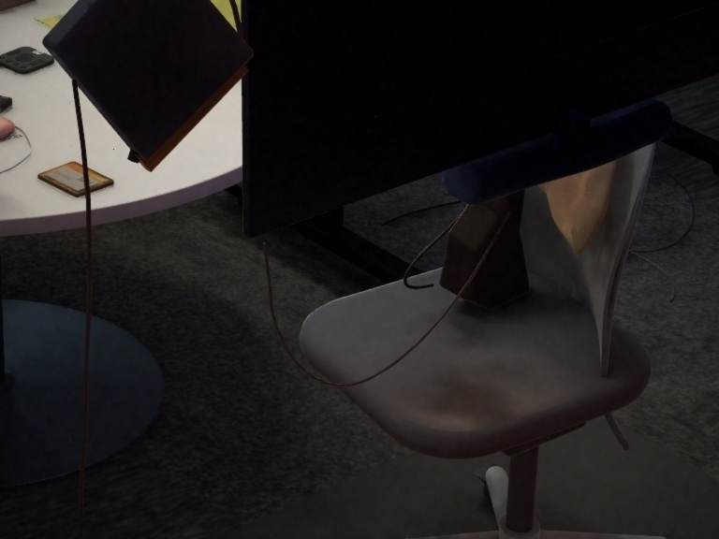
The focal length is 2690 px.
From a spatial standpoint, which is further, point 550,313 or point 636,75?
point 550,313

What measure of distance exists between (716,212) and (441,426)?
74.18 inches

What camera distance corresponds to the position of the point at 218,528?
4826 millimetres

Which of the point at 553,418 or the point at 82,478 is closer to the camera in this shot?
the point at 82,478

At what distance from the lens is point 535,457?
4.473 m

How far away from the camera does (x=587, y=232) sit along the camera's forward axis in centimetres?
430.2

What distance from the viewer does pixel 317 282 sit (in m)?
5.655

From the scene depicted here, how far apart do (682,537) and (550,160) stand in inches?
48.92

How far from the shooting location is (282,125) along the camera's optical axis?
349.1 centimetres

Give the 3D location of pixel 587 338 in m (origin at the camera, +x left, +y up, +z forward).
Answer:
(-0.381, -0.115, 4.496)

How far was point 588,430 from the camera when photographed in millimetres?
5159

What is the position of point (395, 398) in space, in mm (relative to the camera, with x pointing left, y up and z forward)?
(-58, -207, 4326)

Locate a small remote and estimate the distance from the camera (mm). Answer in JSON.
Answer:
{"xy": [21, 55], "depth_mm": 4837}

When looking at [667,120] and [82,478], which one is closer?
[82,478]

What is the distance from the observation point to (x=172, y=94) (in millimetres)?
3267

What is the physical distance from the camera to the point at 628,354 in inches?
175.29

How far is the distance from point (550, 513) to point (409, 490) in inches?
10.42

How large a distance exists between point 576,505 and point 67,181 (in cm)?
117.2
